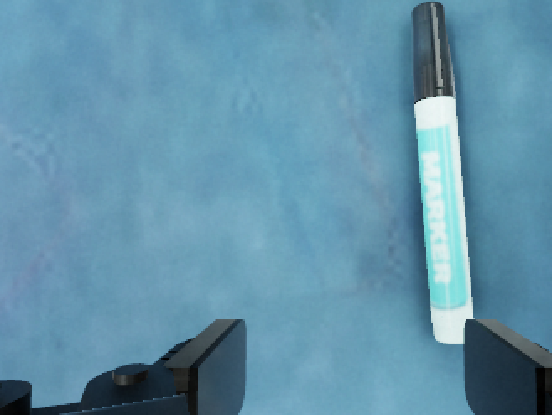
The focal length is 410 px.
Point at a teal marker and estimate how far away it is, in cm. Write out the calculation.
Position in the image: (448, 239)
Edge pixels: (434, 97), (454, 344)
Size in pixels = √((454 − 434)² + (344 − 97)²) = 248 px
True size ≈ 10.1 cm
Distance from the camera = focal length × true size / size in pixels = 410 × 10.1 / 248 = 16.7 cm
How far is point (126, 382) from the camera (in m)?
0.060
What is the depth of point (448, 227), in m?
0.167
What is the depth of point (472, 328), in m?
0.101
